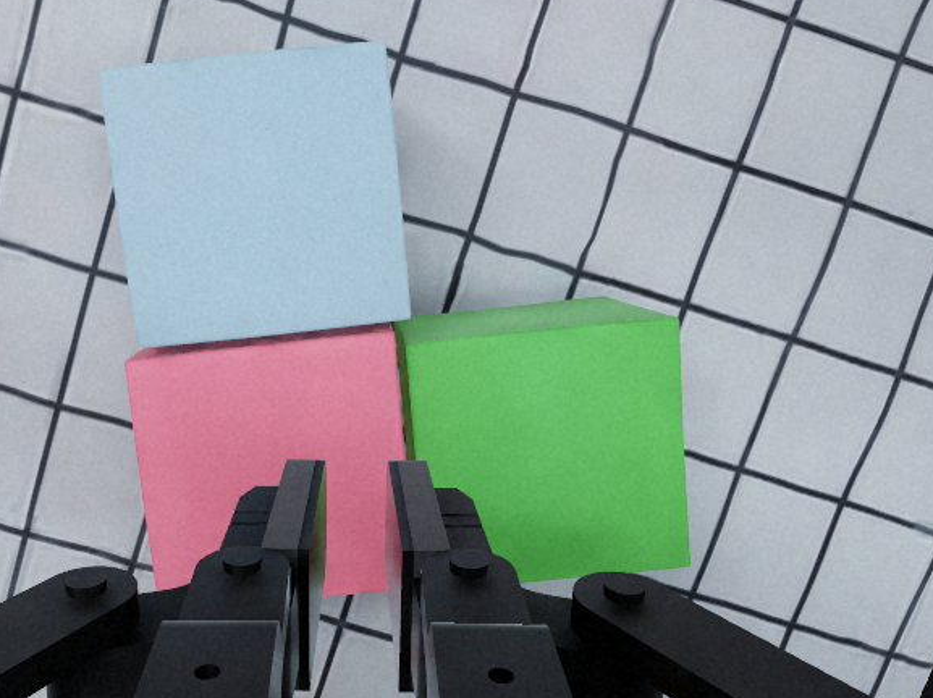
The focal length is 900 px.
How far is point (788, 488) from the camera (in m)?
0.314
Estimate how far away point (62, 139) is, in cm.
29.1
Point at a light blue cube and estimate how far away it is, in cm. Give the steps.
Position in the image: (303, 138)
Edge pixels: (116, 208), (399, 179)
Span in pixels = √((399 - 116)² + (208 - 179)²) = 284 px
Real span ≈ 7.2 cm
Distance = focal length · real span / span in pixels = 900 · 7.2 / 284 = 22.8 cm
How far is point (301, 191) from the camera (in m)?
0.228
